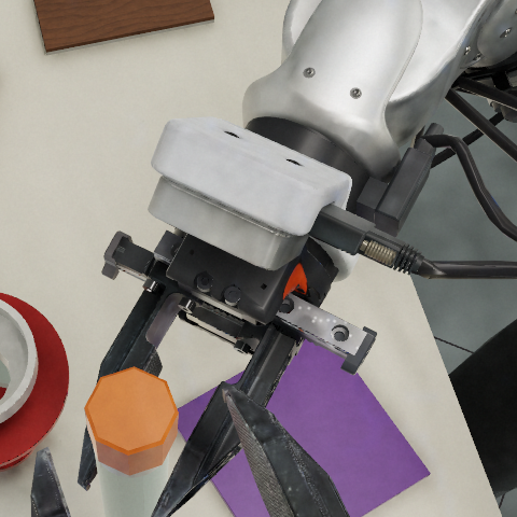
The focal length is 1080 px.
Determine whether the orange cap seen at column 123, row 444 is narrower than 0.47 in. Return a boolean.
false
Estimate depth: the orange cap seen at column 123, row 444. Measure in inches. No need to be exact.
The orange cap seen at column 123, row 444 sits about 12 in away.
